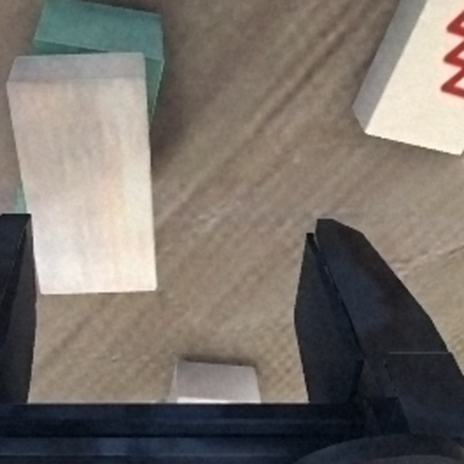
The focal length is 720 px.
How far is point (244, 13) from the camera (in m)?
0.191
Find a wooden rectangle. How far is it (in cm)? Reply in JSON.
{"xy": [445, 70], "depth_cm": 18.4}
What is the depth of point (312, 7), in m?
0.190
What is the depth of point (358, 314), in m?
0.113
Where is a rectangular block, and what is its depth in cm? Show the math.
Position in the image: (49, 97)
Opposite edges: (21, 177), (150, 169)
Size in pixels = √((150 - 21)² + (177 - 169)²) = 129 px
Actual size ≈ 3.0 cm
Distance = focal length × actual size / size in pixels = 720 × 3.0 / 129 = 16.7 cm
